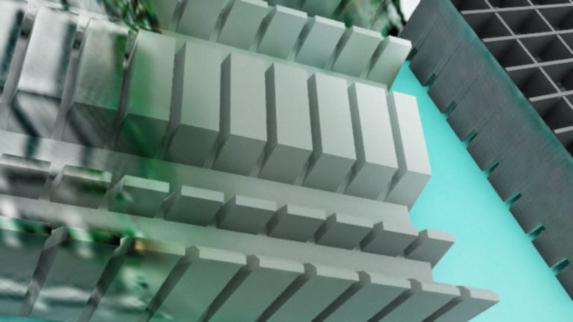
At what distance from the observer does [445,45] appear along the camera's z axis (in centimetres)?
27.6

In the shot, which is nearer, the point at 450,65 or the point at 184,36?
the point at 184,36

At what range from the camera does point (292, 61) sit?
24.7cm

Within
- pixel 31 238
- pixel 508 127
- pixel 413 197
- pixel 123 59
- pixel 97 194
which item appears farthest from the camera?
pixel 508 127

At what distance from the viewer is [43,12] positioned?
0.199m

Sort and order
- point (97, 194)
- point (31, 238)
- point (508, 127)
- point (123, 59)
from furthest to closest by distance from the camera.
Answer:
1. point (508, 127)
2. point (123, 59)
3. point (97, 194)
4. point (31, 238)

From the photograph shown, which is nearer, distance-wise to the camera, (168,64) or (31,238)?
(31,238)

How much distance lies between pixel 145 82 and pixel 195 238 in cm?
4.9

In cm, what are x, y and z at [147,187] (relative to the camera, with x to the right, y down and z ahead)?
(-3.6, 0.7, 17.3)

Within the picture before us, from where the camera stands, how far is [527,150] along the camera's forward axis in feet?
0.827

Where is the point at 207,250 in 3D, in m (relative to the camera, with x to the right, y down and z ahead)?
(-0.018, 0.021, 0.159)

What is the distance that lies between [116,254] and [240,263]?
2.9 cm

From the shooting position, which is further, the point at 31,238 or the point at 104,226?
the point at 104,226

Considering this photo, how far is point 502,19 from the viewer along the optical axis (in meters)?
0.285

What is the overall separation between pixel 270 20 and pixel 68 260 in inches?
4.64

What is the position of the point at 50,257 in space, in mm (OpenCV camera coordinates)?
(-54, 22, 155)

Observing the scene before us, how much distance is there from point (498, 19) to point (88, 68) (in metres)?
0.169

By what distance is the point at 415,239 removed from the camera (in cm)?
20.2

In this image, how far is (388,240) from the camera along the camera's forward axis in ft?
0.647

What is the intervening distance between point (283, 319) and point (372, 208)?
0.178ft

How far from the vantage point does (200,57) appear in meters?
0.212

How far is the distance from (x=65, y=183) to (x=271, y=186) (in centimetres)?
6.5

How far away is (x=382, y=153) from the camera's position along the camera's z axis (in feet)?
0.708
